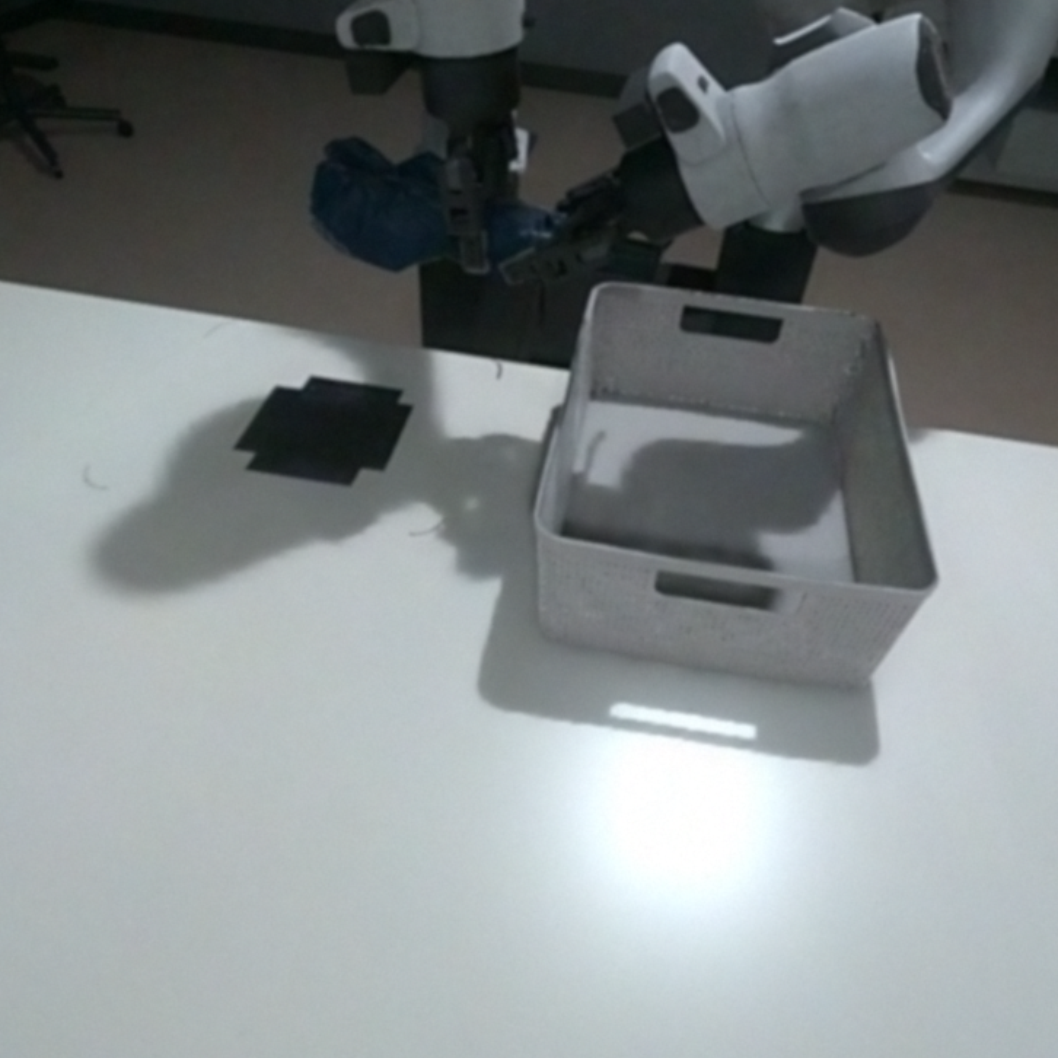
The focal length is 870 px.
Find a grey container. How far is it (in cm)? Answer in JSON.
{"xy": [668, 486], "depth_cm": 81.9}
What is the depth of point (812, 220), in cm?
70.6
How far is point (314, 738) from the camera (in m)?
0.614
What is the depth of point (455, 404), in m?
0.895
